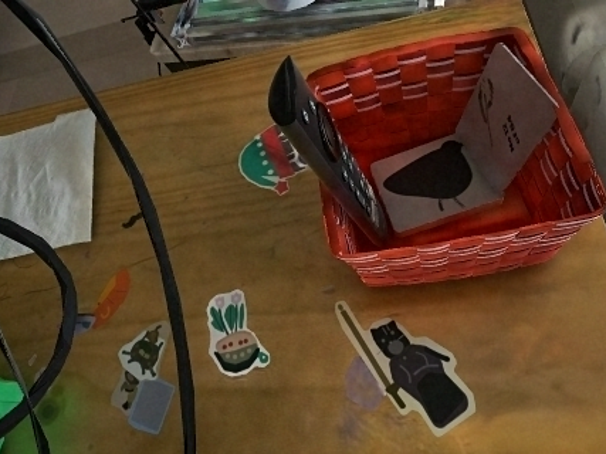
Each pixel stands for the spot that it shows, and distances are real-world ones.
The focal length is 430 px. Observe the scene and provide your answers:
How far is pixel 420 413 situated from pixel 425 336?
4.6 cm

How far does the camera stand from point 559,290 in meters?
0.269

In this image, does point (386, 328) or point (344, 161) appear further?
point (386, 328)

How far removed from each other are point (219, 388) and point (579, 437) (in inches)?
8.55

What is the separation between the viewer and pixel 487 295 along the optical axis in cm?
27.8

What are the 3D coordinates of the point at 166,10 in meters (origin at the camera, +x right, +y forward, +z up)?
(-0.289, 0.917, 0.459)

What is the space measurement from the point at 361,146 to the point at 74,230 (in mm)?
262

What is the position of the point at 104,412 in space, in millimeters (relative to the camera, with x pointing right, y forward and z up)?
(-143, 312, -134)

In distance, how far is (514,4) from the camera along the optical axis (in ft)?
1.206

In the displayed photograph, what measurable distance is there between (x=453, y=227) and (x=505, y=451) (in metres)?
0.137

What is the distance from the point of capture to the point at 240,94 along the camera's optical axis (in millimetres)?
407

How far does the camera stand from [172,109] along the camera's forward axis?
1.383ft

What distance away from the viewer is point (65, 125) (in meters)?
0.446

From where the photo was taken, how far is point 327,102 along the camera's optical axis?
0.297 meters

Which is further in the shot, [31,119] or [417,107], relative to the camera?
[31,119]

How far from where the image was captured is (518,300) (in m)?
0.272

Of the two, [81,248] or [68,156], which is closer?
[81,248]
